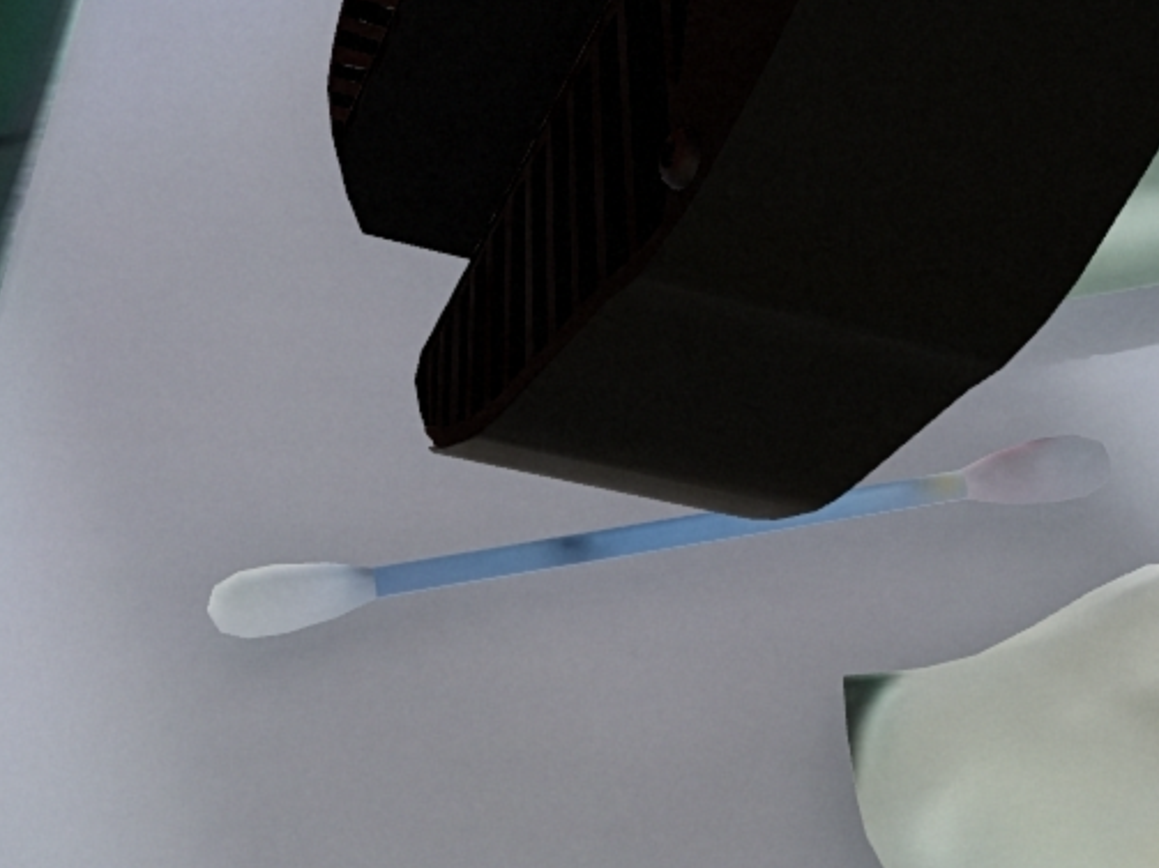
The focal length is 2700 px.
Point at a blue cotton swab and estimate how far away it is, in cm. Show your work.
Position in the image: (261, 592)
Edge pixels: (207, 611), (1108, 457)
Apparent size = √((1108 − 207)² + (611 − 457)²) = 914 px
Real size ≈ 7.9 cm
Depth = focal length × real size / apparent size = 2700 × 7.9 / 914 = 23.3 cm
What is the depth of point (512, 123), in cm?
21.9
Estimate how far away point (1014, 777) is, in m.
0.21
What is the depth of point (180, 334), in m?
0.26
